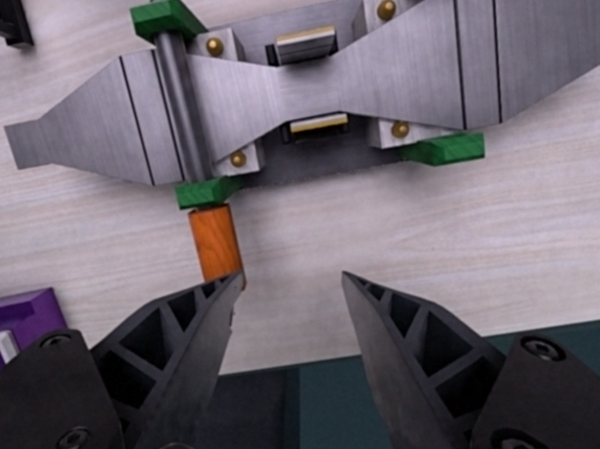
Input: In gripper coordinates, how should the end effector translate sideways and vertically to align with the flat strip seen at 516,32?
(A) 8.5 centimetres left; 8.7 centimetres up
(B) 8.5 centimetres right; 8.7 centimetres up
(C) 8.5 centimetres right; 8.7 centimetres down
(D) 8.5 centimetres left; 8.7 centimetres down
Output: (B)
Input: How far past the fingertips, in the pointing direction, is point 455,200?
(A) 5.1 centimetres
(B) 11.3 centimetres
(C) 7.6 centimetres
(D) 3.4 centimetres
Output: (C)
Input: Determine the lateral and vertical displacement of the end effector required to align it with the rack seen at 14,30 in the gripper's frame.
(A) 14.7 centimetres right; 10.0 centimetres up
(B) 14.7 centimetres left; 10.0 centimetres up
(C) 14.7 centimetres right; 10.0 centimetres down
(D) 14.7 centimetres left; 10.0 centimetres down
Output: (B)
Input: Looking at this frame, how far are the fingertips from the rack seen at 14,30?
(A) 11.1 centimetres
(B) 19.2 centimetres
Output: (B)
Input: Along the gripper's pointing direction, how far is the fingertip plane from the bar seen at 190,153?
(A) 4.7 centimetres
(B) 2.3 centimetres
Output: (B)
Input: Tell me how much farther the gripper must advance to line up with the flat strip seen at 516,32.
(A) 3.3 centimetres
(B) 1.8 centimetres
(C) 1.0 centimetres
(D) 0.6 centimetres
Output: (A)
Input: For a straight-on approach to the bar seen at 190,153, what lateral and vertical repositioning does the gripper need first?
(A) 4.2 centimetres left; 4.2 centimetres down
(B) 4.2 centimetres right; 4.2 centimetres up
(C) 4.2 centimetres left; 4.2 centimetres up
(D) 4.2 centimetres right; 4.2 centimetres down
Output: (C)
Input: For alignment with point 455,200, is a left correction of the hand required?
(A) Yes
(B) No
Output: (B)
